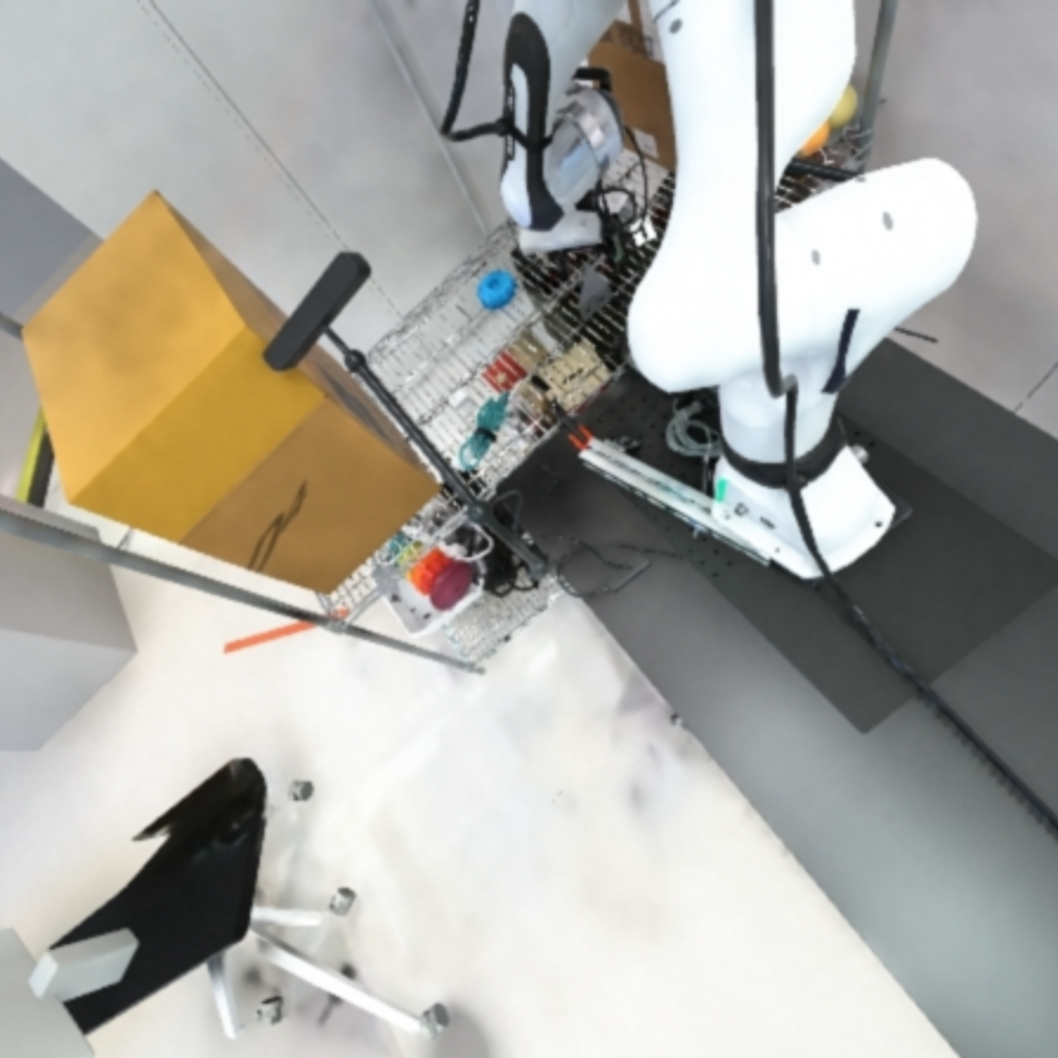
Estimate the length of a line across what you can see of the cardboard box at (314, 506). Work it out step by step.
Real size: about 37.6 cm
Opposite edges: (268, 575), (381, 411)
Size in the image = sqrt((381 - 268)^2 + (575 - 411)^2) = 199 px
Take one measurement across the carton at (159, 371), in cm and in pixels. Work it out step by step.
Real size: about 36.1 cm
Opposite edges: (59, 469), (247, 286)
Size in the image = sqrt((247 - 59)^2 + (469 - 286)^2) = 262 px
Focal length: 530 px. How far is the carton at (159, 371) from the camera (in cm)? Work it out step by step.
Depth = focal length * real size / size in the image = 530 * 36.1 / 262 = 73.0 cm
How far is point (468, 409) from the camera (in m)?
1.09
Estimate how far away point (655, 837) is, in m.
1.36
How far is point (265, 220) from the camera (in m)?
1.50
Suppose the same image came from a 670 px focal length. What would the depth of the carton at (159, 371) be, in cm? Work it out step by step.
Depth = focal length * real size / size in the image = 670 * 36.1 / 262 = 92.3 cm
